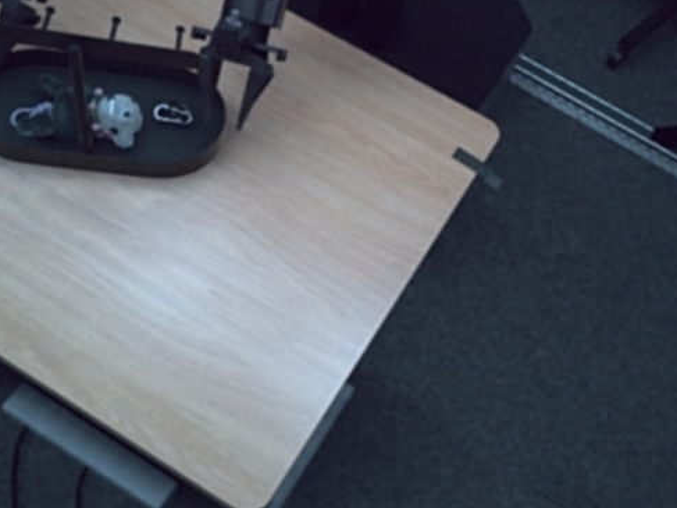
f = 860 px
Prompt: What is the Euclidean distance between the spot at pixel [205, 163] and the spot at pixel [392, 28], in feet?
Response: Around 2.7 feet

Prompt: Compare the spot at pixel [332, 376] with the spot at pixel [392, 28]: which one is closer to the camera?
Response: The spot at pixel [332, 376]

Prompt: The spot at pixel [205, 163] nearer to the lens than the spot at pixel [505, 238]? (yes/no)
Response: Yes

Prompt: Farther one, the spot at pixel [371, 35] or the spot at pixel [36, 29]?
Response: The spot at pixel [371, 35]

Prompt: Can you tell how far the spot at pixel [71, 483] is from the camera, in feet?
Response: Around 4.7 feet

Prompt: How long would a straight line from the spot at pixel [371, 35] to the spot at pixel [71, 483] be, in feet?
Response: Around 3.2 feet

